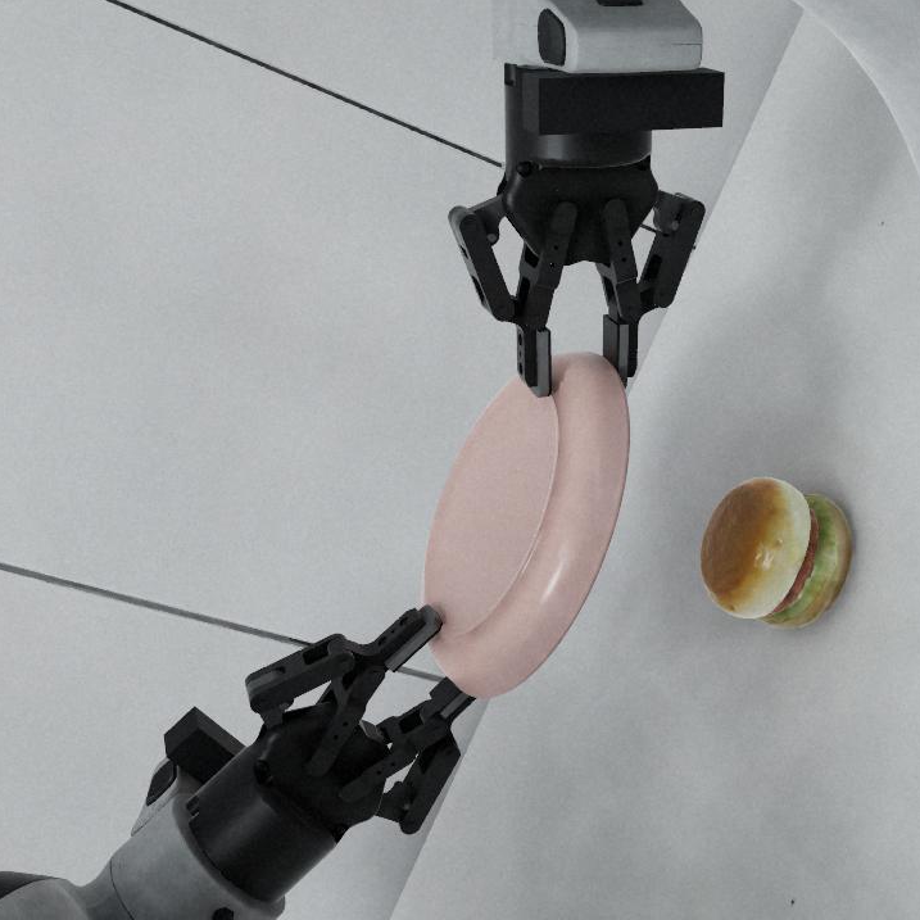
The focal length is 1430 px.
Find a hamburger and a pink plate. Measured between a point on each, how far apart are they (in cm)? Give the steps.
Hamburger: at (762, 565), depth ≈ 81.1 cm
Pink plate: at (521, 476), depth ≈ 76.3 cm
Gap across the image ≈ 14.4 cm
Depth gap = 81.1 - 76.3 = 4.8 cm
Total distance = √(gap across the image² + depth gap²) = √(14.4² + 4.8²) = 15.2 cm
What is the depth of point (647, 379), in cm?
113.0
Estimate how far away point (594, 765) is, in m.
1.01
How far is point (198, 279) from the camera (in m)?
1.01
